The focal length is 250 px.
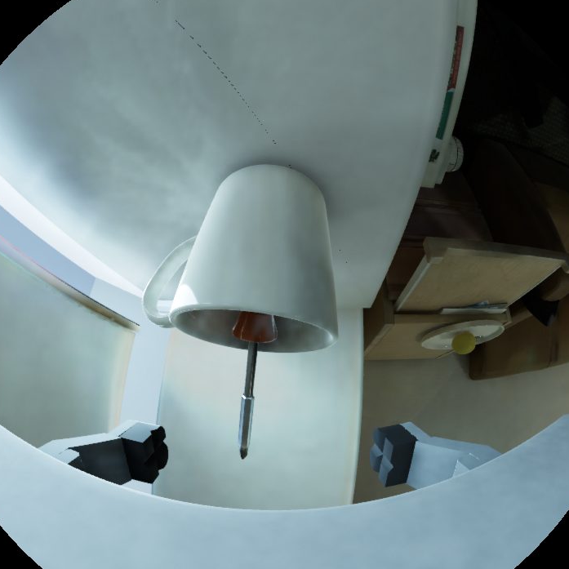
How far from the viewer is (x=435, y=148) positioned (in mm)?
263

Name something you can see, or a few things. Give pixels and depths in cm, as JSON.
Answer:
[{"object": "wooden furniture", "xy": [517, 268], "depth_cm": 33.4}, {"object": "yellow lemon", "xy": [459, 344], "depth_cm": 55.1}, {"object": "white mug", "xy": [260, 267], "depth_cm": 10.2}, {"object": "red screwdriver", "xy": [249, 328], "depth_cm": 14.9}]

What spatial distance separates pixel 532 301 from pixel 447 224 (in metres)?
0.352

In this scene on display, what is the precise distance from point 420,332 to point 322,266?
0.622 meters

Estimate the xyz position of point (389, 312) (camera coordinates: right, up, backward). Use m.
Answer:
(0.257, -0.066, -0.567)

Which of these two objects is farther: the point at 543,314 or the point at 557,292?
the point at 543,314

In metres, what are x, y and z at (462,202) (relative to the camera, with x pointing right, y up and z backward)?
(0.596, 0.282, -0.656)

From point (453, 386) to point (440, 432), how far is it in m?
0.225

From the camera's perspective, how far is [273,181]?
0.131m

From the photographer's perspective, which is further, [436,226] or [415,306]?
[436,226]

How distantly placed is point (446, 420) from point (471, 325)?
710 mm

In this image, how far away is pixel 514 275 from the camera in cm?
35.8

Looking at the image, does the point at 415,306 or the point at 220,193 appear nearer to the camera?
the point at 220,193

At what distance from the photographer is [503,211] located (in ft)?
1.900

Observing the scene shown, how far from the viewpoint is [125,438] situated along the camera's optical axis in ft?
0.187

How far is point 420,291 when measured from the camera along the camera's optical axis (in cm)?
47.0

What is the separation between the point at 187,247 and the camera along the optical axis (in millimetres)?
165

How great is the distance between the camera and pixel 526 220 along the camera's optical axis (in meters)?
0.472
